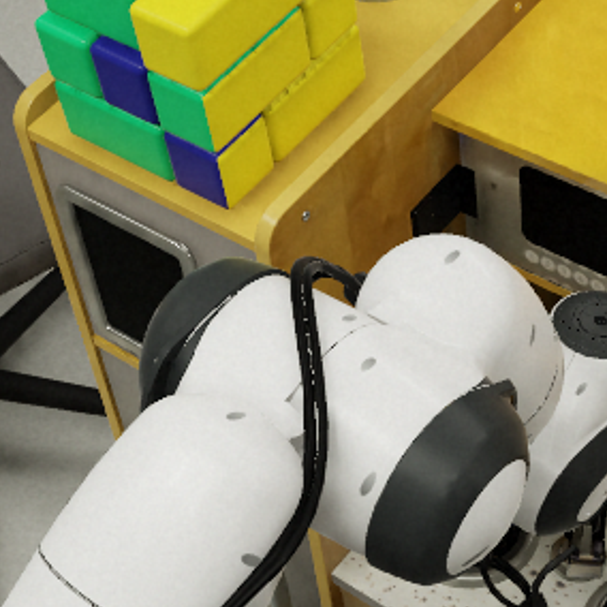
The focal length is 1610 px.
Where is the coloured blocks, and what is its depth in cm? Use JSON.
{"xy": [133, 24], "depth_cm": 110.0}
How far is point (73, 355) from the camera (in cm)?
249.6
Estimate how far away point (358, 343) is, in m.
0.805
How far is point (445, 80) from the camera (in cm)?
126.4
